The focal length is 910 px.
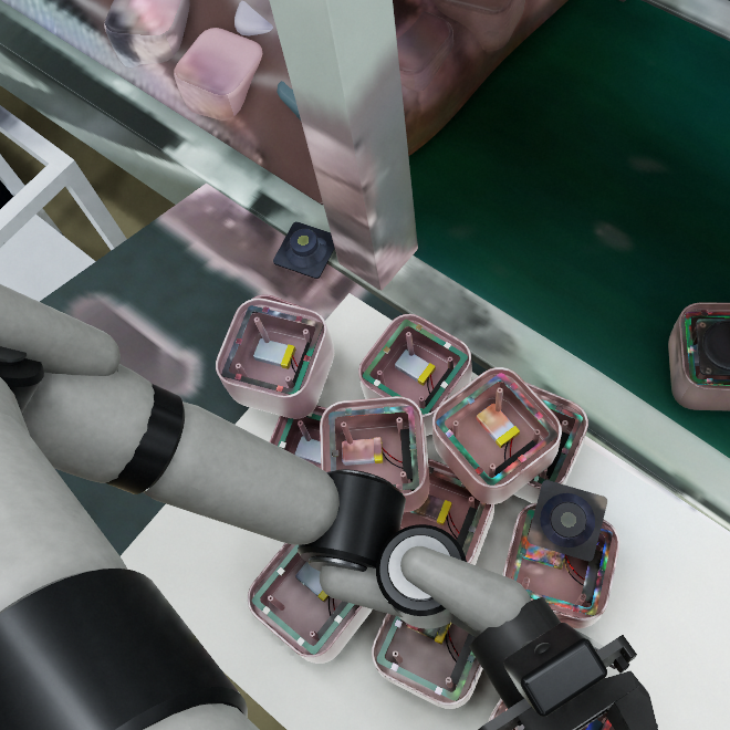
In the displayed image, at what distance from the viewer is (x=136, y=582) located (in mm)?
315

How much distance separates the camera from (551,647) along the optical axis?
18.75 inches

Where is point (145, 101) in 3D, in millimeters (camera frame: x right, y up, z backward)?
(-251, 301, -1038)

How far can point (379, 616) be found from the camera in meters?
0.783

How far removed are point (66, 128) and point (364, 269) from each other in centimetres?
54.9

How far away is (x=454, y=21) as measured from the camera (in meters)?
0.947

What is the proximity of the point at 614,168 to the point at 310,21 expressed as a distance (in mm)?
458

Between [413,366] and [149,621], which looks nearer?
[149,621]

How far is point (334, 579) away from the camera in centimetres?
59.4

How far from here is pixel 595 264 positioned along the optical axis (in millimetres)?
901

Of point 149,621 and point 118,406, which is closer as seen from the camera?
point 149,621

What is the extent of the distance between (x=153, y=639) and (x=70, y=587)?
0.107 feet

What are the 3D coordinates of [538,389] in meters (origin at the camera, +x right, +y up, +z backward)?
(0.149, -0.021, -0.790)

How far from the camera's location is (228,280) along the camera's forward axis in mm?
931

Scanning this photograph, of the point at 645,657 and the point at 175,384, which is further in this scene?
the point at 175,384

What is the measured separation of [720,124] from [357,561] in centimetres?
64.2

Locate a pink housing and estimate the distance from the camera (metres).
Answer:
[486,446], 0.771 metres

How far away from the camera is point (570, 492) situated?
740 mm
